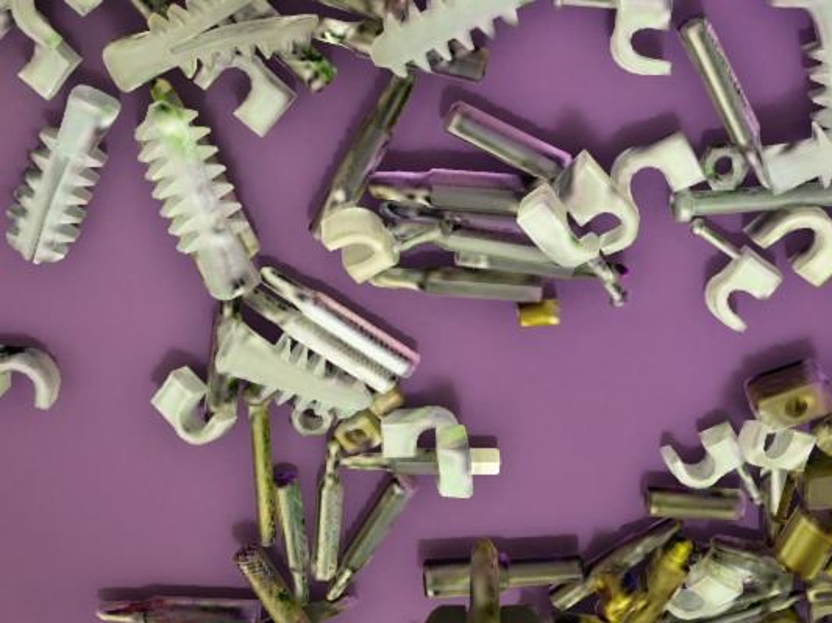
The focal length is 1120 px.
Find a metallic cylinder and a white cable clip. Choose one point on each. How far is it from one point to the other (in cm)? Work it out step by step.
Metallic cylinder: pixel (667, 495), depth ≈ 20.2 cm
White cable clip: pixel (455, 450), depth ≈ 18.5 cm
Offset in the image plane ≈ 3.9 cm
Depth offset = 20.2 − 18.5 = 1.7 cm
Total distance = √(offset in the image plane² + depth offset²) = √(3.9² + 1.7²) = 4.3 cm
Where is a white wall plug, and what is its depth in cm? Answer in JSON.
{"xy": [451, 13], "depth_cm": 15.7}
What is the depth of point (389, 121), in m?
0.167
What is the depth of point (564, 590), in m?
0.210
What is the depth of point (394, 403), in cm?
19.0
